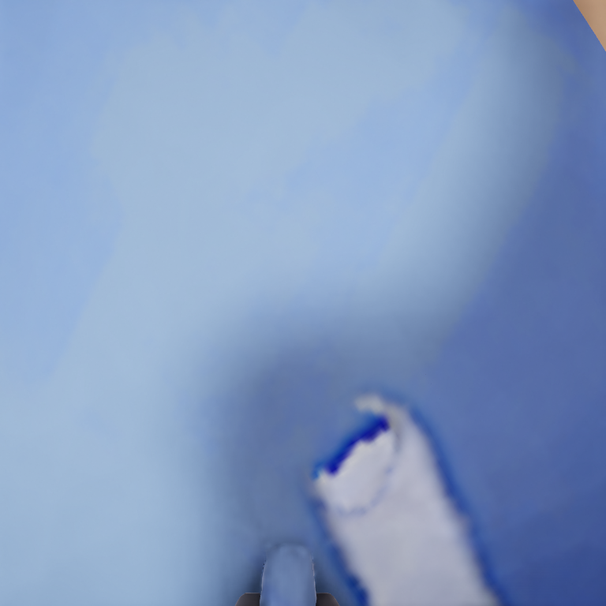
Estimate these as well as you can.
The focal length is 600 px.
- Tell me by how much the point at [555, 21] is farther from the camera than the point at [103, 478].
Options: 7.0 centimeters | 3.3 centimeters
- 3.3 centimeters
- Compute the depth of the point at [411, 259] in camera coordinates.
Options: 30.9 centimeters | 11.7 centimeters | 19.0 centimeters | 50.3 centimeters
- 11.7 centimeters
- What distance separates the point at [313, 63] from the camera?
Options: 20.9 centimeters | 11.7 centimeters
- 11.7 centimeters
- What's the distance from my viewpoint to the point at [336, 152]?
Options: 25.6 centimeters | 11.6 centimeters | 17.2 centimeters | 7.8 centimeters
- 11.6 centimeters
- So how far is the point at [411, 259] from the point at [336, 152]?
Options: 0.6 centimeters | 2.5 centimeters | 0.3 centimeters | 1.3 centimeters
- 2.5 centimeters
- The point at [316, 524]: less than 6.6 centimeters from camera?
Options: Yes | No
- No
- Depth reading at the point at [30, 268]?
Options: 10.4 centimeters | 5.9 centimeters | 18.5 centimeters
- 10.4 centimeters
